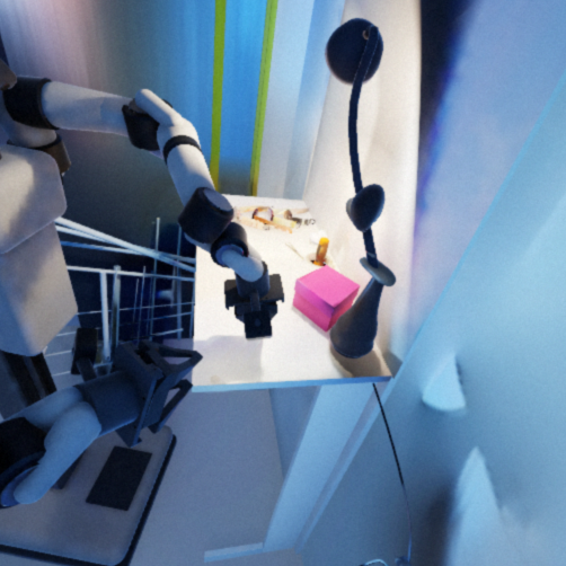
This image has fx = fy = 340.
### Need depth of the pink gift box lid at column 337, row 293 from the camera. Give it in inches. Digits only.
28.2

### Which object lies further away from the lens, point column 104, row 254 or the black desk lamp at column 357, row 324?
point column 104, row 254

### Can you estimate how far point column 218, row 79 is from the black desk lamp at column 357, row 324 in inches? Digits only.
43.7

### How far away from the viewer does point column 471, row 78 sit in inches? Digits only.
18.7

